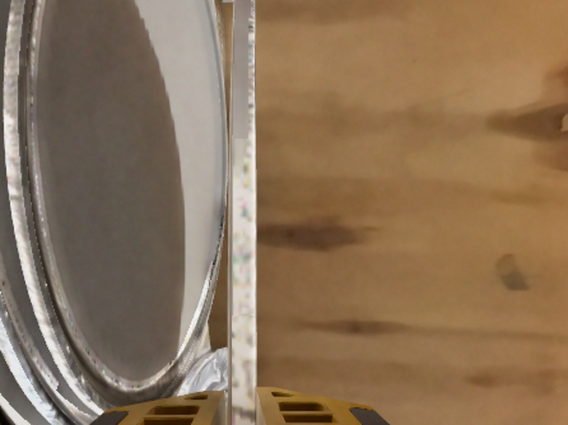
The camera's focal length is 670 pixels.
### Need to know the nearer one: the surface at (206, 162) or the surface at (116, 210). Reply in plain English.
The surface at (116, 210) is in front.

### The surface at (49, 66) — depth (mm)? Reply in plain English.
Roughly 251 mm from the viewpoint.

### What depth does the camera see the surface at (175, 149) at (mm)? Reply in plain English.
It's roughly 395 mm from the lens.

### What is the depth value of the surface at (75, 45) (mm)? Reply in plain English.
Close to 272 mm.

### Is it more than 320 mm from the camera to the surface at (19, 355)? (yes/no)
no

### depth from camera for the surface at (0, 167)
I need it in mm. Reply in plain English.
Depth: 232 mm.

